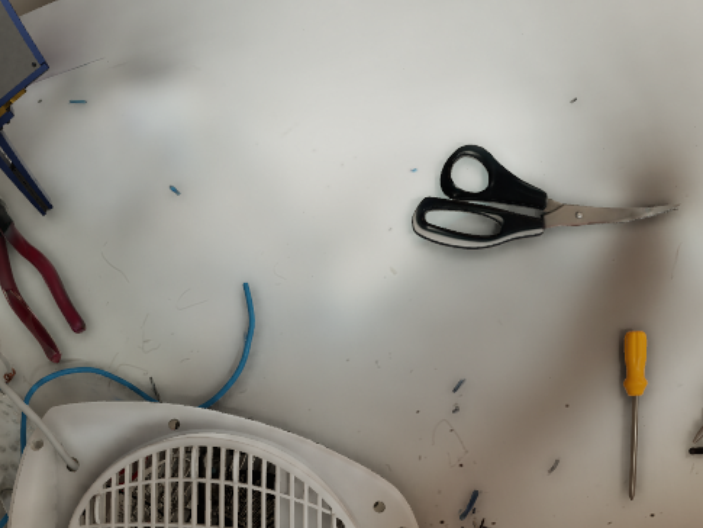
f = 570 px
### Of the point at x=467, y=145 and the yellow handled screwdriver at x=635, y=389, which sits deeper in the scene? Reply in plain English.
My answer is the point at x=467, y=145.

### What's the depth to the black handled scissors at x=518, y=192? Reply in plain English.
It's 415 mm away.

### Determine the distance from the point at x=229, y=462 to the white casing cover at x=367, y=509. Reply in plain English.
approx 115 mm

### Does the white casing cover at x=367, y=509 fall at a range of less than 610 mm from the camera?
yes

### Does the point at x=5, y=29 fall at a range of less than 600 mm from the camera?
yes

### What is the depth value of the point at x=564, y=225? Reply in plain English.
Somewhere near 410 mm.

